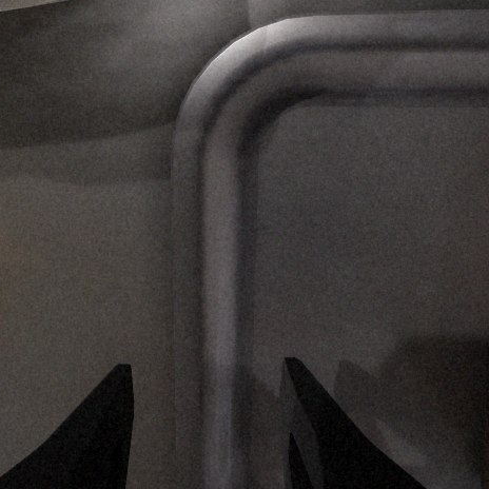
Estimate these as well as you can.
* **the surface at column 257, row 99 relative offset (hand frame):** right 13 mm, up 46 mm and forward 61 mm
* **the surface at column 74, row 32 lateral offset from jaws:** left 43 mm
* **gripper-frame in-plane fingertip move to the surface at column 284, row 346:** right 25 mm and down 32 mm
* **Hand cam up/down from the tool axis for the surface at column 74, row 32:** up
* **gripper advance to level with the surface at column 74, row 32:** 83 mm
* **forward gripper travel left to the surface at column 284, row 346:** 49 mm
